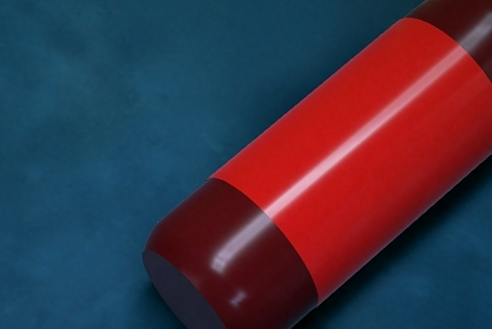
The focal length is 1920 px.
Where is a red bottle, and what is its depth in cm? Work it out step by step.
Pixel: (420, 131)
Endpoints: (311, 92), (416, 218)
Span in pixels = sqrt((416 - 311)^2 + (218 - 92)^2) = 164 px
True span: about 4.8 cm
Depth = focal length * true span / span in pixels = 1920 * 4.8 / 164 = 56.2 cm
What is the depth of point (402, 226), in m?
0.556
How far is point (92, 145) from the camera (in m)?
0.605
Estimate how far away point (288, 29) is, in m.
0.623
